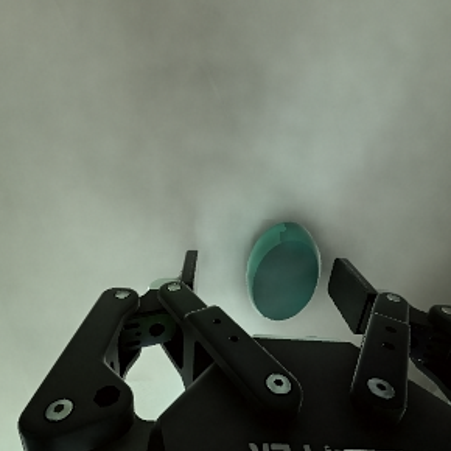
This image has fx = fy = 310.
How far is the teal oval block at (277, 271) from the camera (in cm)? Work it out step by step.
Real size ≈ 3.9 cm
Endpoints: (247, 271), (320, 271)
Size in pixels = 320 - 247 = 73 px
Distance from the camera = focal length * real size / size in pixels = 310 * 3.9 / 73 = 16.6 cm
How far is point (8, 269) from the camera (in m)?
0.183
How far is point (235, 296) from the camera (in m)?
0.193
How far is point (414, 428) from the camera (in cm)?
7.2
